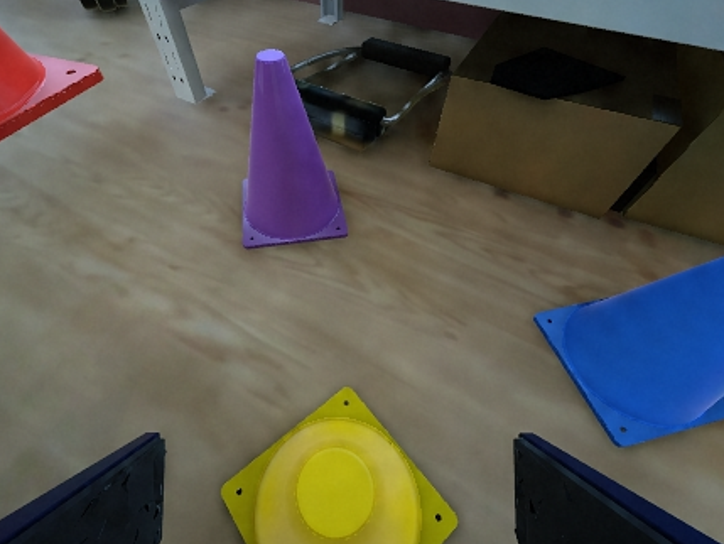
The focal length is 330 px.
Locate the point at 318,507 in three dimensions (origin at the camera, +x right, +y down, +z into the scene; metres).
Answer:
(-0.014, 0.073, 0.097)

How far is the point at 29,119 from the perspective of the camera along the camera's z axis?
0.496 ft

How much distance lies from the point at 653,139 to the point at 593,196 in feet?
0.259

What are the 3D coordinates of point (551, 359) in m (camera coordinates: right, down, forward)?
(0.178, 0.084, 0.326)

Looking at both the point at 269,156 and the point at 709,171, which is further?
the point at 709,171

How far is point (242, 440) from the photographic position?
0.852 ft

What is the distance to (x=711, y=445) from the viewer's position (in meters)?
0.288

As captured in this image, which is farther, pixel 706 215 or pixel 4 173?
pixel 4 173

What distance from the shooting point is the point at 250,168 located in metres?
0.361

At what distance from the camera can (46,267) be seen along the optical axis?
1.150 feet

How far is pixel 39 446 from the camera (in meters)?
0.243

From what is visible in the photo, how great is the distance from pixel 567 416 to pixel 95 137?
0.726 metres

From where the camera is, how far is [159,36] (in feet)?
1.691

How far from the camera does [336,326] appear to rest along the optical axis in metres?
0.330

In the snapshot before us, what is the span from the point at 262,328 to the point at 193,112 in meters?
0.455

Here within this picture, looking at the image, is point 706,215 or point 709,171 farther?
point 706,215

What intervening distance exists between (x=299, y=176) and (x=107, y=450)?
304mm
